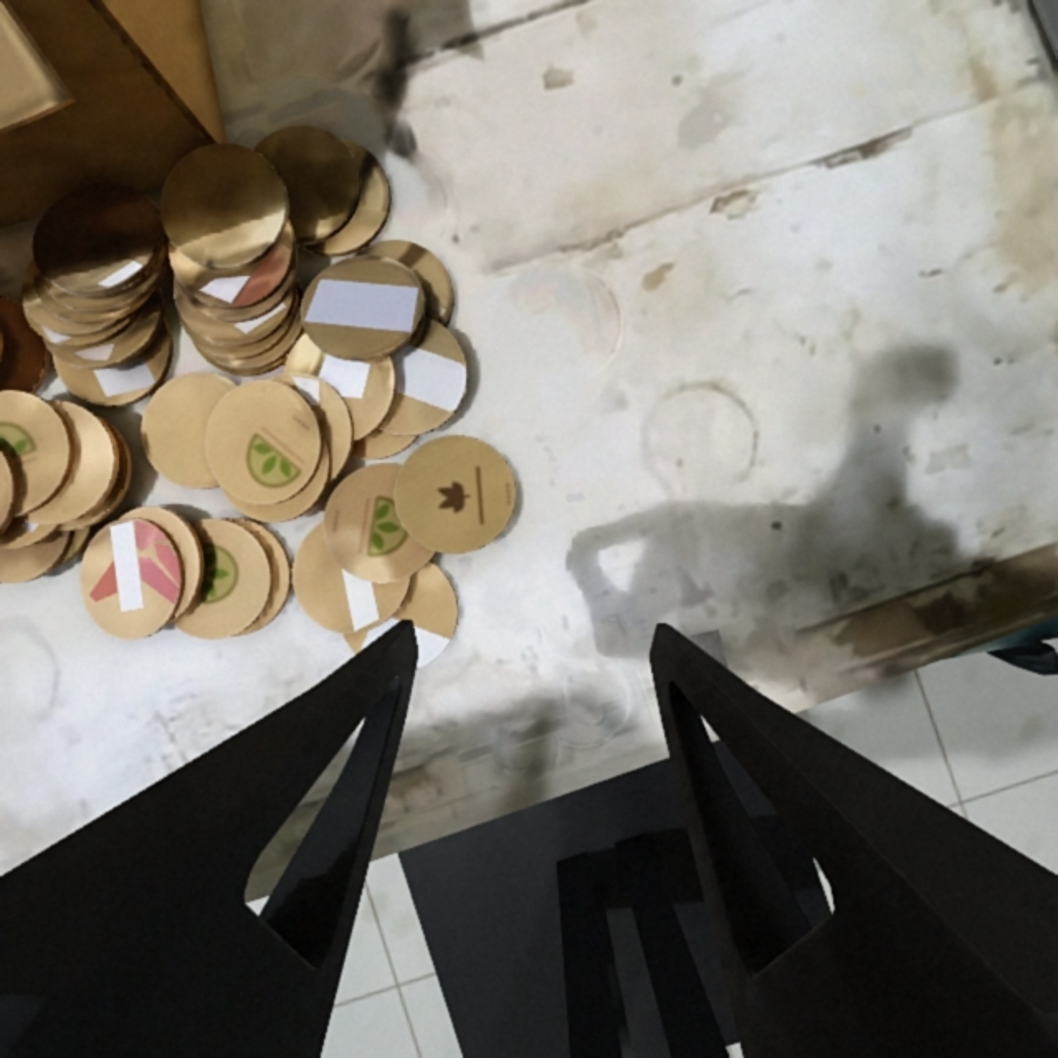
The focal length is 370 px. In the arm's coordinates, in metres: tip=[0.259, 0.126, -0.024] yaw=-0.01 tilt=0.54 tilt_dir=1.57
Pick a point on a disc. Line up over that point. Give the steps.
Disc: pixel (83, 343)
Going straight down, the gripper lands at: (533, 597)
Offset right in the picture: about -0.204 m
Offset up in the picture: about 0.113 m
Picture right, in the arm's axes = (cos(yaw), sin(yaw)) = (cos(-0.01), sin(-0.01)) = (1.000, -0.010)
Picture up, in the arm's axes = (-sin(yaw), cos(yaw)) = (0.010, 1.000)
Move = offset right * picture right + offset up * picture up = -0.204 * (1.000, -0.010) + 0.113 * (0.010, 1.000) = (-0.203, 0.115) m
New position = tip + move = (0.259, 0.126) + (-0.203, 0.115) = (0.056, 0.241) m
Distance to move = sqrt((-0.203)^2 + 0.115^2) = 0.233 m
Lined up before the move (within 0.02 m)? 0.233 >= 0.02, so no
